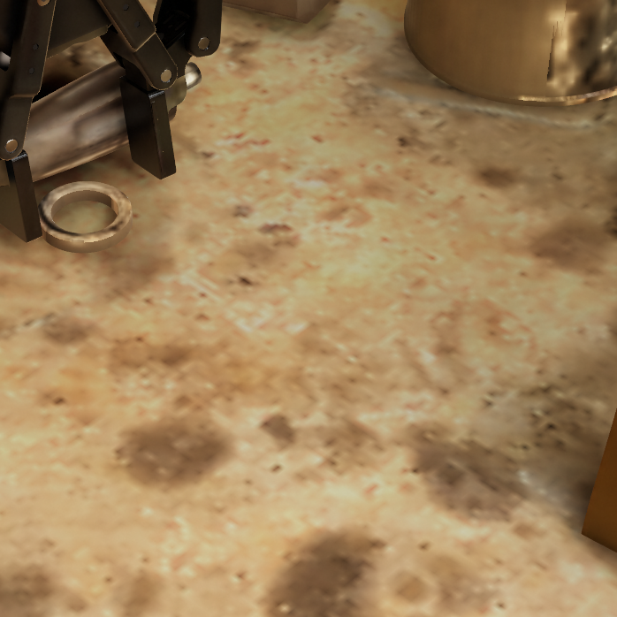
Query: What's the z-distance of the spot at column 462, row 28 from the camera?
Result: 1.034 m.
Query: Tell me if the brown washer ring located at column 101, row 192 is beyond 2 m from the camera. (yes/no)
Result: No.
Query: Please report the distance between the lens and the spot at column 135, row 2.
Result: 0.936 m.
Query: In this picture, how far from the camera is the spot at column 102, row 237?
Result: 0.974 m.
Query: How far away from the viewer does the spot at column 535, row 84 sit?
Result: 1.037 m.
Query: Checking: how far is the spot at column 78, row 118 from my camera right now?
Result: 0.991 m.
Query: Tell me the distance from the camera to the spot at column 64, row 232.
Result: 0.976 m.
